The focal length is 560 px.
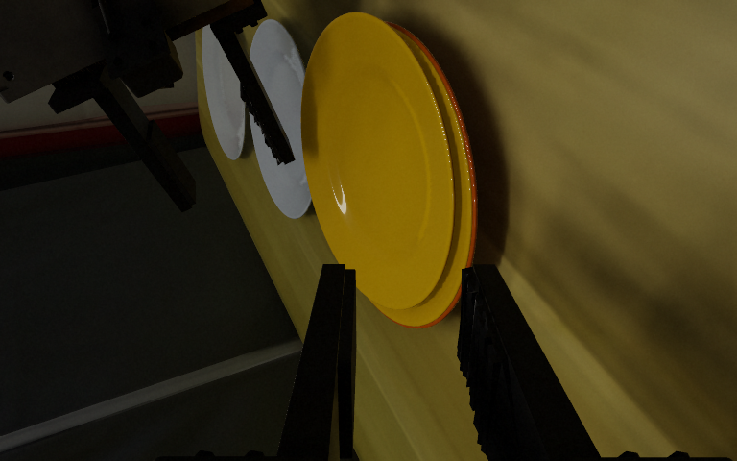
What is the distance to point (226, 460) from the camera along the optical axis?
3.43 inches

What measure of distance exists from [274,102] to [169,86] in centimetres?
18.9

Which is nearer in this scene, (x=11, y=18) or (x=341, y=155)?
(x=11, y=18)

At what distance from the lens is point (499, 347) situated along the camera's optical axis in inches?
4.93

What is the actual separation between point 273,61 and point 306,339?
13.31 inches

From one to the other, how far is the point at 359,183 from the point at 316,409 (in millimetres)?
210

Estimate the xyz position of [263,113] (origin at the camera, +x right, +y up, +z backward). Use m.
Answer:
(-0.056, 0.062, -0.302)

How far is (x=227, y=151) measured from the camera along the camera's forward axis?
1.884 feet

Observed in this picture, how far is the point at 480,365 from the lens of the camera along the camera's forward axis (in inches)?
5.40

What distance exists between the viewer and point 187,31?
0.267 meters

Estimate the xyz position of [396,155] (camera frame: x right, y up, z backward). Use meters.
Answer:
(0.013, 0.036, -0.267)

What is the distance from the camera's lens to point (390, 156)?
272 mm

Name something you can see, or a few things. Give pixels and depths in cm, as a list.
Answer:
- orange plate [474, 225]: 21.7 cm
- yellow plate [408, 223]: 27.1 cm

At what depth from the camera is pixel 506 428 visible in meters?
0.119

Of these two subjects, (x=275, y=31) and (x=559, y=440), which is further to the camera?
(x=275, y=31)

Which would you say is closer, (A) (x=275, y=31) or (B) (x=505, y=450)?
(B) (x=505, y=450)

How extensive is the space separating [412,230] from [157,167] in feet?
0.469

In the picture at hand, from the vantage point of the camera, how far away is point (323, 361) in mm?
118
